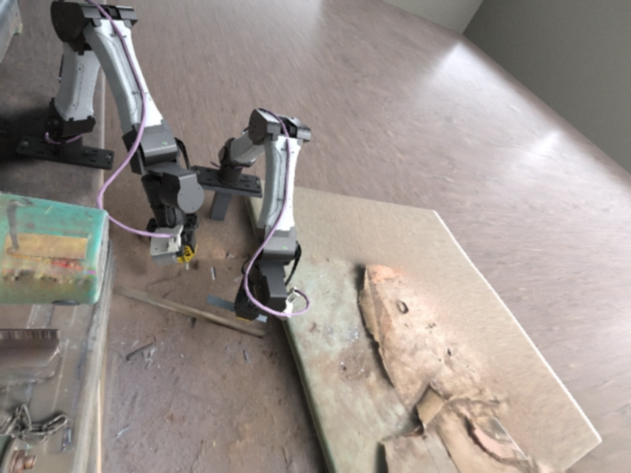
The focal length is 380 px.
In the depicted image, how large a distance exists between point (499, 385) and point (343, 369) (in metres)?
0.52

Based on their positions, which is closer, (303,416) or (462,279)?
(303,416)

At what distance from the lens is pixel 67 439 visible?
51.6 cm

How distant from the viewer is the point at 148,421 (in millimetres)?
759

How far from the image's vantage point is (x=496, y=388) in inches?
44.27

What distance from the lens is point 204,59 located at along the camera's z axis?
189.5 cm

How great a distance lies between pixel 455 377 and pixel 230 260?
730mm

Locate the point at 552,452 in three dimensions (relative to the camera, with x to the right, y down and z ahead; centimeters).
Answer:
(64.8, 59.1, 104.5)

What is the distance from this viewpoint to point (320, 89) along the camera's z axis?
87.19 inches

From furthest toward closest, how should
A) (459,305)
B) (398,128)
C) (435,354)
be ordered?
(398,128), (459,305), (435,354)

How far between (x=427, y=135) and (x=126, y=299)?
79.40 inches

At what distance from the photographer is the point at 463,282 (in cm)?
141.9

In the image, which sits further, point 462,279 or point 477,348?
point 462,279

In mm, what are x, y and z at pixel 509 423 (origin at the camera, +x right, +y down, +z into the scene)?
(534, 515, 1055)

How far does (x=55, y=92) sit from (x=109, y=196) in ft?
1.10

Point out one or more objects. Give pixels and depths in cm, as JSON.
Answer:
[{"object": "metal chain", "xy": [29, 428], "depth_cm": 50.7}, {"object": "long thin brown bar", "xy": [238, 327], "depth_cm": 97.7}]

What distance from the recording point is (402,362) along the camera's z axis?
3.420 ft

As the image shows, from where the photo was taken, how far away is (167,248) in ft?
2.35
